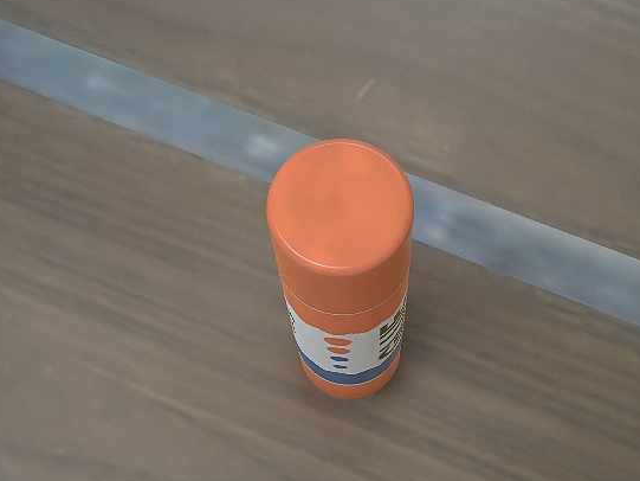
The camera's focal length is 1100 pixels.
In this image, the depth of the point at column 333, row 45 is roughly 0.33 meters.
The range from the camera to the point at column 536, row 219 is 0.31 meters.
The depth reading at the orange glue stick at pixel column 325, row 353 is 0.25 meters.
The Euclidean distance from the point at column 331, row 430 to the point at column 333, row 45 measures 0.12 meters.
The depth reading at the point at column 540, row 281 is 0.30 meters.
